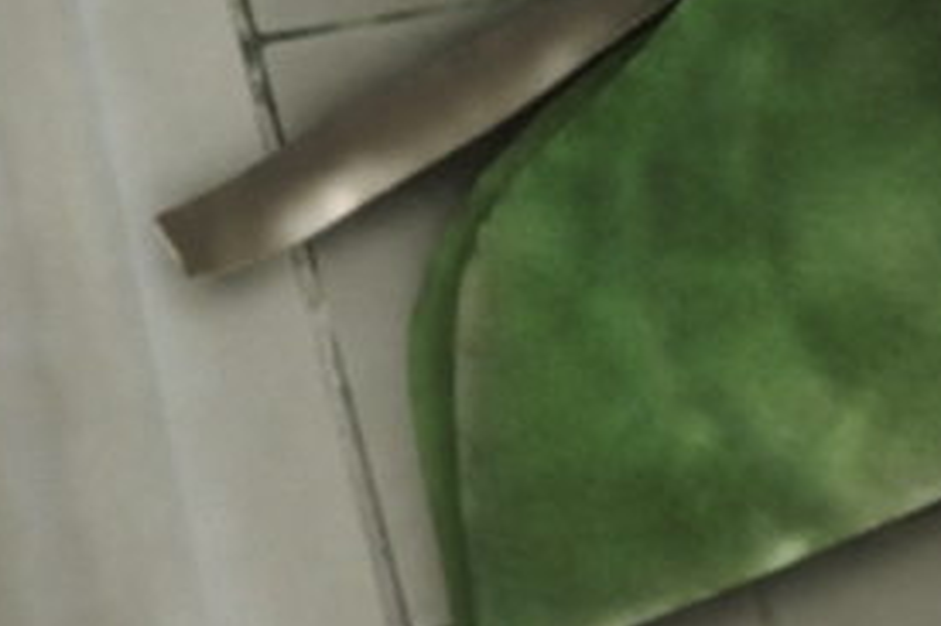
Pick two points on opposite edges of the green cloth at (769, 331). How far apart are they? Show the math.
Actual size: about 9.2 cm
Endpoints: (651, 27), (849, 536)
Apparent size = sqrt((849 - 651)^2 + (536 - 27)^2) = 546 px
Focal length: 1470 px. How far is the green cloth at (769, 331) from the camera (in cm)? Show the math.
Depth = focal length * actual size / apparent size = 1470 * 9.2 / 546 = 24.8 cm
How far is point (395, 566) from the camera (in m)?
0.24
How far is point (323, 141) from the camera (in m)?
0.25
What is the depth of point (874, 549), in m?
0.25
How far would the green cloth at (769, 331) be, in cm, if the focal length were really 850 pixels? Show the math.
Depth = focal length * actual size / apparent size = 850 * 9.2 / 546 = 14.3 cm
